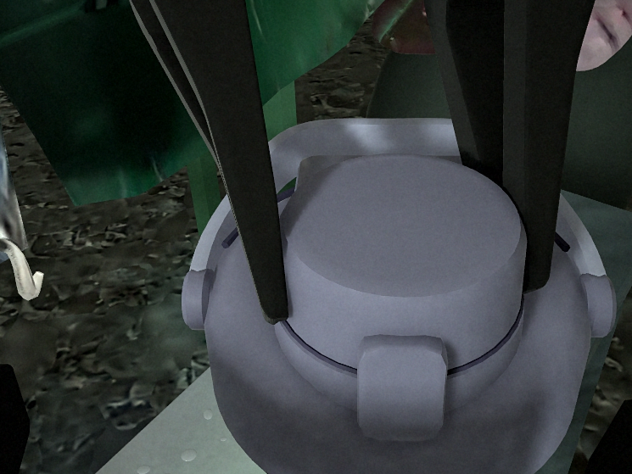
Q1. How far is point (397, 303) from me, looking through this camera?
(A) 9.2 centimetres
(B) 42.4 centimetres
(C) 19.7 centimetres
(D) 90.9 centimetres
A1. (A) 9.2 centimetres

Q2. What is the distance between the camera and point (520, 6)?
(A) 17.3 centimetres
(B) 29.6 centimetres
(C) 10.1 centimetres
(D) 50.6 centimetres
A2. (C) 10.1 centimetres

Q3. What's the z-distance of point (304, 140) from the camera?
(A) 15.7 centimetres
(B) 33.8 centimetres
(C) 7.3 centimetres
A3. (A) 15.7 centimetres

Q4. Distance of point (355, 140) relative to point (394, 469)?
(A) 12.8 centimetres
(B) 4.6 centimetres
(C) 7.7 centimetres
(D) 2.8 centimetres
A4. (C) 7.7 centimetres

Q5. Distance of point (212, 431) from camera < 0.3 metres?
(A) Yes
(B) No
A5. (B) No

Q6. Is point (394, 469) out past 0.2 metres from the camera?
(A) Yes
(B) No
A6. (B) No

